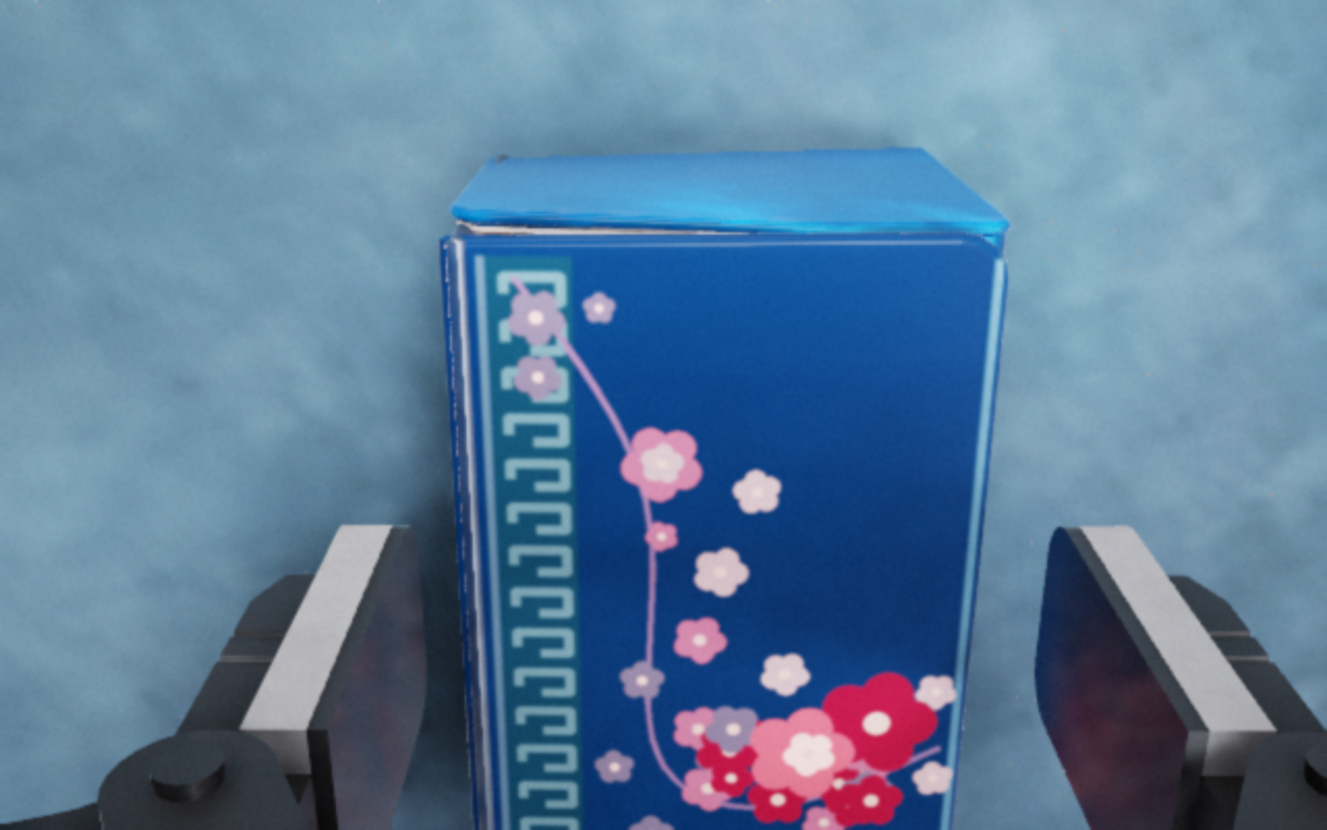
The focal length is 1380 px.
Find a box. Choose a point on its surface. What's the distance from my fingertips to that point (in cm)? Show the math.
Where the fingertips would meet: pixel (732, 611), depth ≈ 14.1 cm
Box: pixel (679, 465), depth ≈ 13.7 cm
Ahead = object depth - fingertip depth = 13.7 - 14.1 = -0.4 cm
Right of the fingertips ≈ -0.6 cm
Down from the fingertips ≈ -1.5 cm
Distance = √(ahead² + right² + down²) = √((-0.4)² + (-0.6)² + (-1.5)²) = 1.7 cm
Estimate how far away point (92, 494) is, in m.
0.18
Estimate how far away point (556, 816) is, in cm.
15.3
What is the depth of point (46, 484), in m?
0.18
